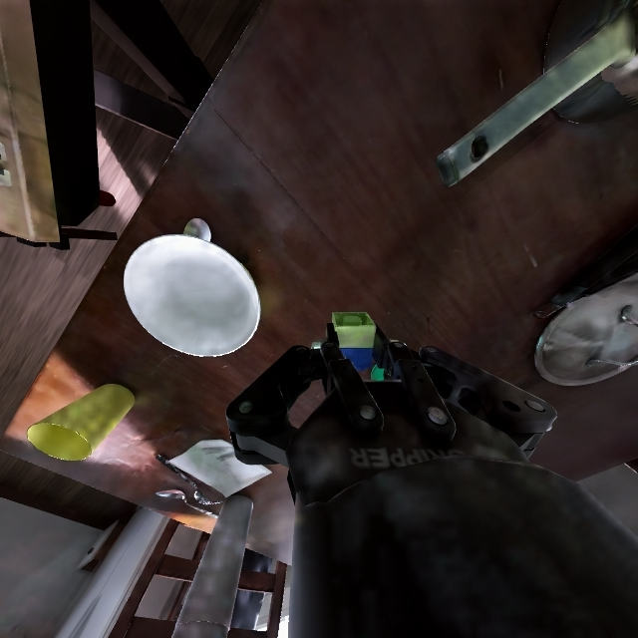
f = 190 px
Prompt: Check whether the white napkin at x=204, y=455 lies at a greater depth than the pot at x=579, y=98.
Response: yes

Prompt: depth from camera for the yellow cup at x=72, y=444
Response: 28.5 cm

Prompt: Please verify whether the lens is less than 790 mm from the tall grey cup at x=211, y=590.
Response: yes

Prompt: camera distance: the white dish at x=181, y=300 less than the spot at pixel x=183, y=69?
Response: yes

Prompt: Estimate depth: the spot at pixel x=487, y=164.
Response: 21.3 cm

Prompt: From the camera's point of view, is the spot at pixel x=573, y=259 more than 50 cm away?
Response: no

